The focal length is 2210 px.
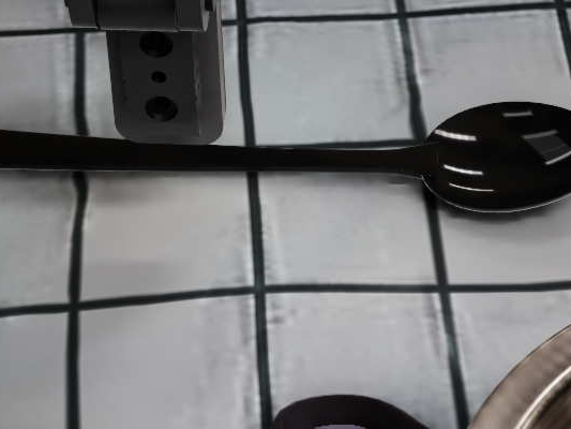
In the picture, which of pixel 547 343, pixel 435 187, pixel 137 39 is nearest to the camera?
pixel 547 343

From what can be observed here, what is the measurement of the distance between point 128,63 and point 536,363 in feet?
0.34

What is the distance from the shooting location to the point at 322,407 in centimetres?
41.8

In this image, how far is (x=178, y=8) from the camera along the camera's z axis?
393mm

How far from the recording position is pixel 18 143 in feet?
1.60

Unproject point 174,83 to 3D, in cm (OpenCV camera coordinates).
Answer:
(-2.2, -2.6, 43.0)

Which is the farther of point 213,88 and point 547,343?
point 213,88

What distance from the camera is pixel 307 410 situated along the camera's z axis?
16.43 inches

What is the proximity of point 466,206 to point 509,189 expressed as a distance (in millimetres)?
13

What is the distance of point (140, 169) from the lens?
48.4 cm

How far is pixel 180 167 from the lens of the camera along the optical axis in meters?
0.48

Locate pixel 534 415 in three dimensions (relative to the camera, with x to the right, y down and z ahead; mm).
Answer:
(41, 33, 368)

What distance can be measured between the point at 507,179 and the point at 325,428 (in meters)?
0.09

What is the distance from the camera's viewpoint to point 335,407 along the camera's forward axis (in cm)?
41.8

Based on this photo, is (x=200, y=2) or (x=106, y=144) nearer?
(x=200, y=2)

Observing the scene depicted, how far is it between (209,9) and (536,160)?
0.356 feet

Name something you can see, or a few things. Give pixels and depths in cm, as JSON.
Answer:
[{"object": "black spoon", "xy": [501, 161], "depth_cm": 48.1}]

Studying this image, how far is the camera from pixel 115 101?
443 millimetres
